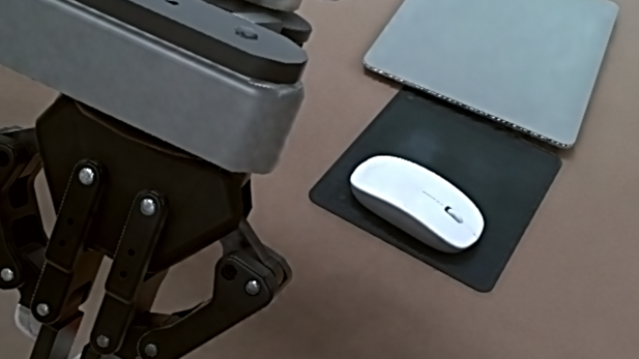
- If you measured the white computer mouse at <428, 212> with a tape, what would you get along its longest side?
- Around 11.2 cm.
